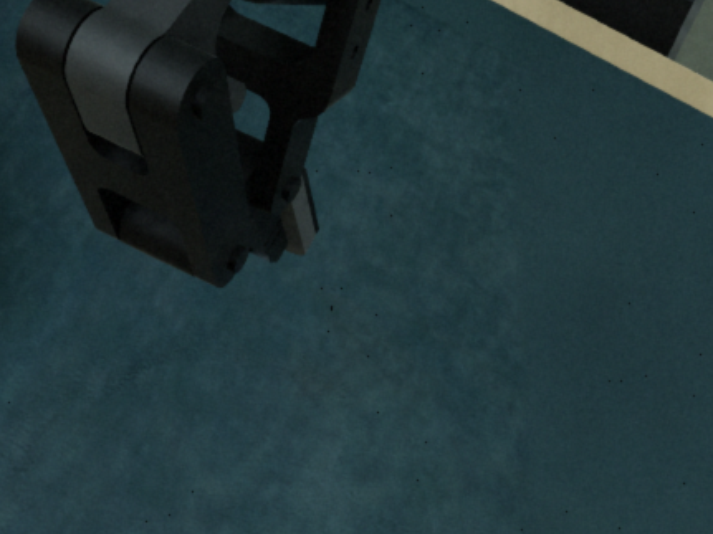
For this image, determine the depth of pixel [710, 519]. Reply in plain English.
Looks like 50.2 centimetres.
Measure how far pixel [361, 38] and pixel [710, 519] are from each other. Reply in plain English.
Just about 41.0 centimetres.
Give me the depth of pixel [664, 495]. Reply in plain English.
The camera is 50.7 centimetres from pixel [664, 495].
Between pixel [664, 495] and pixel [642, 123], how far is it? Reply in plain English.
It comes to 20.9 centimetres.
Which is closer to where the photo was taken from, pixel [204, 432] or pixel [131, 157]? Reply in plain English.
I'd say pixel [131, 157].
